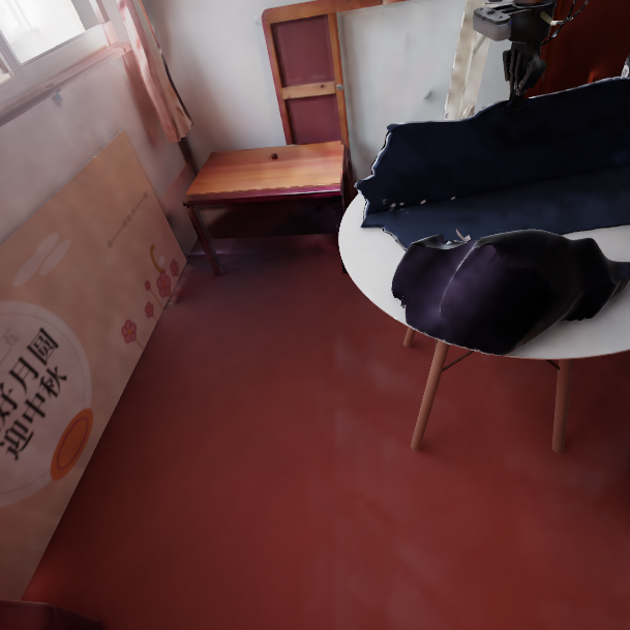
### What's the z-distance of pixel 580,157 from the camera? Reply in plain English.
Close to 1003 millimeters.

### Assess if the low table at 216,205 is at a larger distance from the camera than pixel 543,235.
Yep

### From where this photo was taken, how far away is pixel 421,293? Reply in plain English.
About 745 millimeters from the camera.

